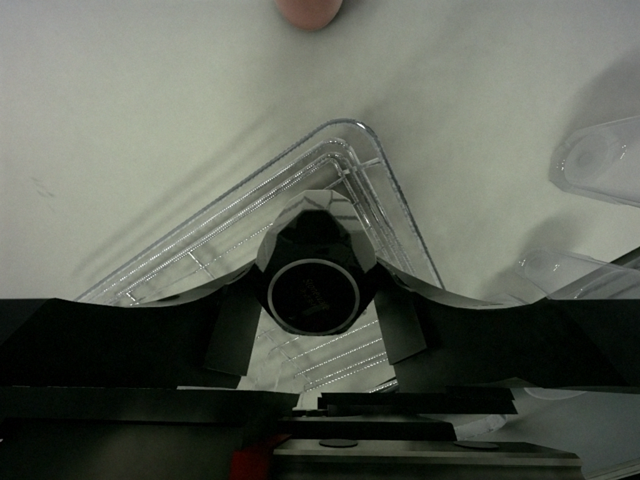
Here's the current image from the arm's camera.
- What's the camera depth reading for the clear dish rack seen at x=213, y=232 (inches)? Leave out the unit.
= 7.3
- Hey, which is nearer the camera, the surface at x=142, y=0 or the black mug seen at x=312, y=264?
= black mug seen at x=312, y=264
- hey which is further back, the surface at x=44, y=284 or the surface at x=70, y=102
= surface at x=44, y=284
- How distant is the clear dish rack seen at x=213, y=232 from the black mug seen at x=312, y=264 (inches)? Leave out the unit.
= 5.3
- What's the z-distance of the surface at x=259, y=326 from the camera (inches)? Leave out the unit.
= 10.5
